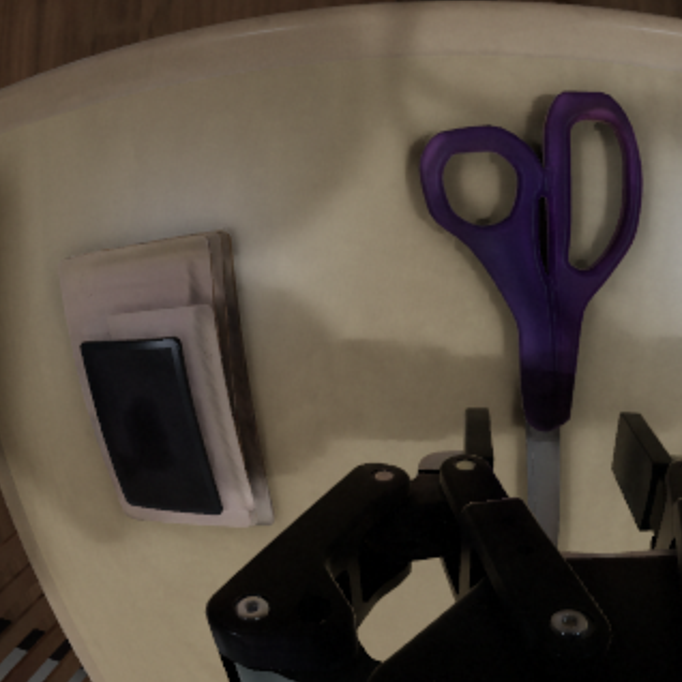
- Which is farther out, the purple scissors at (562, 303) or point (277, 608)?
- the purple scissors at (562, 303)
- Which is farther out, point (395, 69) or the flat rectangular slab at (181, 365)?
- the flat rectangular slab at (181, 365)
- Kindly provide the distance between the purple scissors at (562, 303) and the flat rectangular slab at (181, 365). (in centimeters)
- approx. 13.4 centimeters
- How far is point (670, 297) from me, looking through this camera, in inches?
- approx. 6.5 inches
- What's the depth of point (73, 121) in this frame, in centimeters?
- approx. 19.6 centimeters
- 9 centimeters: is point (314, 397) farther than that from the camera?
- yes
